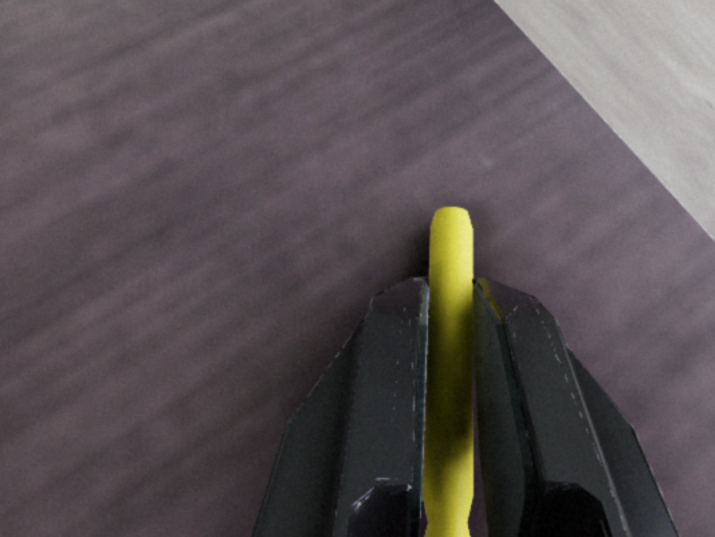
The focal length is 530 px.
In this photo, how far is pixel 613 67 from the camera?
94.6 cm

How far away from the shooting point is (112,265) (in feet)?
0.369

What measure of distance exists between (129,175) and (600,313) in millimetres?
100

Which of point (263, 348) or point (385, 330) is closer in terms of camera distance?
point (385, 330)

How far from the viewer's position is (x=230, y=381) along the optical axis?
104 millimetres

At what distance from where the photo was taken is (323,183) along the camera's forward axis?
4.44 inches

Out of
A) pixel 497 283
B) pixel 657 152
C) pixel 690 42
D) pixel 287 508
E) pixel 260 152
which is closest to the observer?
pixel 287 508

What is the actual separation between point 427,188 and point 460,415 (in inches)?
1.84

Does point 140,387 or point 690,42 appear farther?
point 690,42

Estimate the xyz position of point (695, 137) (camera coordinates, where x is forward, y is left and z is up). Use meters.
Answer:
(0.888, -0.644, 0.248)

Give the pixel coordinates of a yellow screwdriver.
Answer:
[446,521]

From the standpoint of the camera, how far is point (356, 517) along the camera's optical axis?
0.050 m

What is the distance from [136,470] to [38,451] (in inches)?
0.66

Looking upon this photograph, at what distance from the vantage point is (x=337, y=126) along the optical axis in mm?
116

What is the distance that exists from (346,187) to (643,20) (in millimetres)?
1158

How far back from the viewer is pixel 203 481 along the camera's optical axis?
10.0 centimetres

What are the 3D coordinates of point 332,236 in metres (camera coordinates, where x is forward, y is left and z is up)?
(0.109, 0.004, 0.007)

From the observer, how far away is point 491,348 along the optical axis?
0.242 ft
